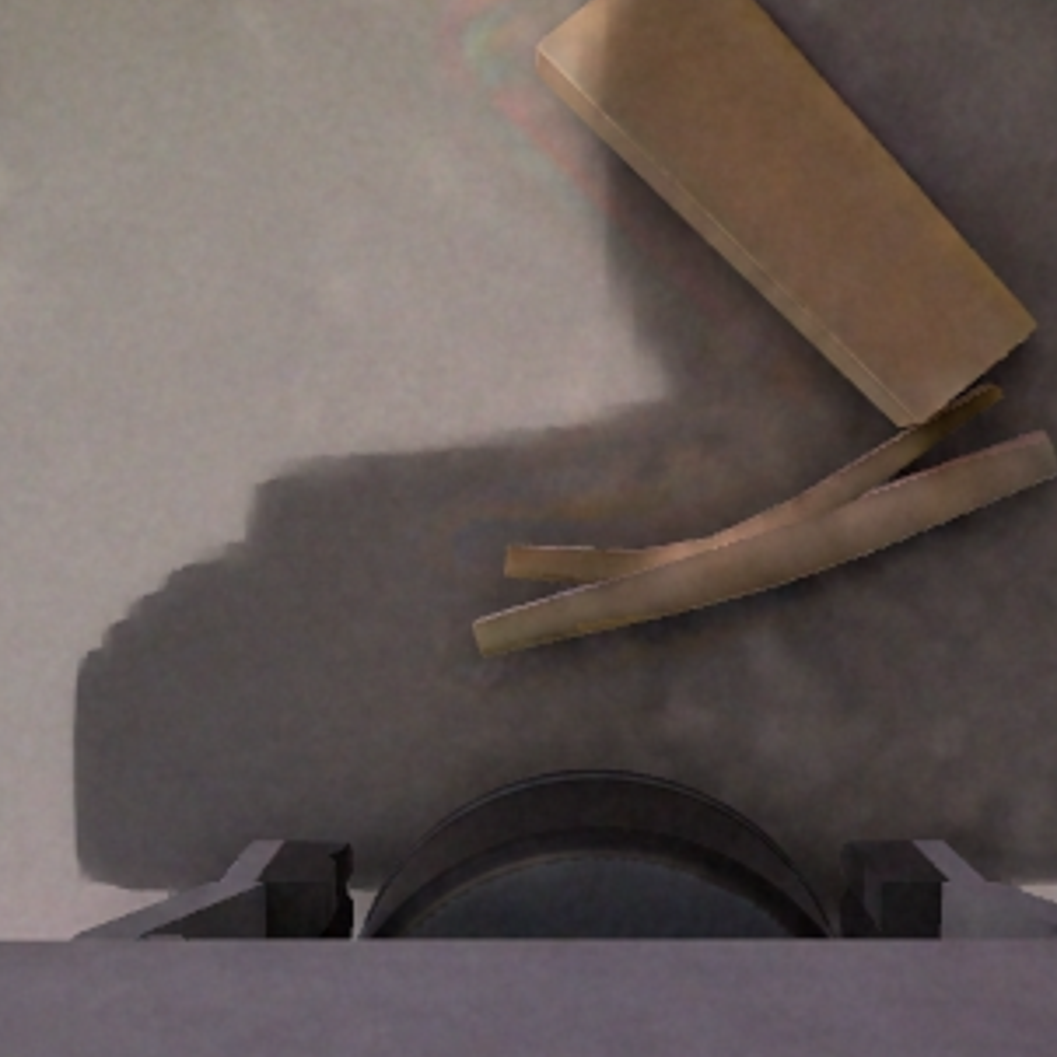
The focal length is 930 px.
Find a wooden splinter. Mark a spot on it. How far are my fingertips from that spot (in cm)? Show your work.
Where the fingertips would meet: at (596, 882), depth ≈ 14.6 cm
Wooden splinter: at (628, 593), depth ≈ 14.7 cm
Forward = object depth − fingertip depth = 14.7 − 14.6 = 0.1 cm
Right of the fingertips ≈ 0.5 cm
Down from the fingertips ≈ -4.5 cm
Total distance = √(forward² + right² + down²) = √(0.1² + 0.5² + (-4.5)²) = 4.5 cm
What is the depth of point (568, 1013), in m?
0.080
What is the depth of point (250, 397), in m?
0.153
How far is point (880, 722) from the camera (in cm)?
15.6
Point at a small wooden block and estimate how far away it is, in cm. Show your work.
Location: (701, 96)
Opposite edges: (716, 248), (860, 122)
Span in pixels = √((860 − 716)² + (248 − 122)²) = 191 px
Real span ≈ 2.8 cm
Depth = focal length × real span / span in pixels = 930 × 2.8 / 191 = 13.6 cm
